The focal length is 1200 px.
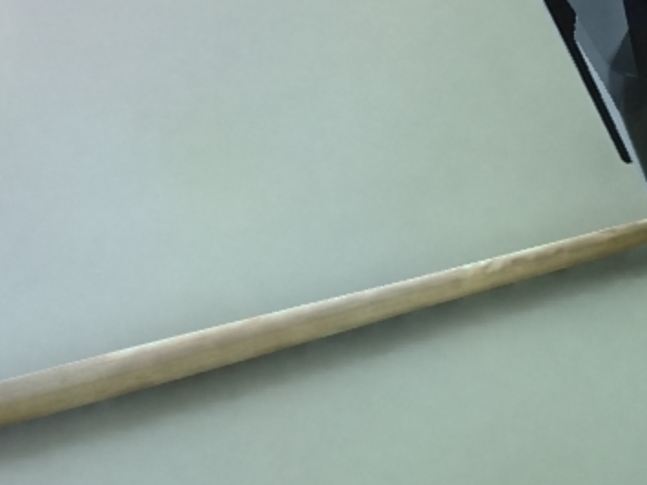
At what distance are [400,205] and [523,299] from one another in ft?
0.142

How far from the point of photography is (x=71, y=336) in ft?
0.924

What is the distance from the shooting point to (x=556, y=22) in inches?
9.67

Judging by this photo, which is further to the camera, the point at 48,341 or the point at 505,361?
the point at 48,341

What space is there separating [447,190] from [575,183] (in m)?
0.031

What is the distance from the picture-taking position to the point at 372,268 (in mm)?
281

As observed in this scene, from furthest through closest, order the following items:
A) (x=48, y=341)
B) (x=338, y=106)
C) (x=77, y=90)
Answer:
(x=77, y=90) → (x=338, y=106) → (x=48, y=341)

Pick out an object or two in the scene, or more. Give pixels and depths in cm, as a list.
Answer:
- wooden chopstick (400, 299): 26.5 cm

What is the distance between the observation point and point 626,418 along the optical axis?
0.795 feet

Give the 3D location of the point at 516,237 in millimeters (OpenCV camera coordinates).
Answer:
(45, -1, 281)

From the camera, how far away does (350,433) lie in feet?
0.822

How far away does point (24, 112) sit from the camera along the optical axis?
34.4 cm

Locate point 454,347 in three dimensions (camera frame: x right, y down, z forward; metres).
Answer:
(0.029, 0.023, 0.262)

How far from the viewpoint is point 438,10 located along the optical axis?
0.347 meters

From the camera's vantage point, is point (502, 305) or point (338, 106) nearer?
point (502, 305)

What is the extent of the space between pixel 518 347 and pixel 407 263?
3.6cm

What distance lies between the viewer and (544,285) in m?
0.270

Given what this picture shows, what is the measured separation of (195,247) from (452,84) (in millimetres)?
84
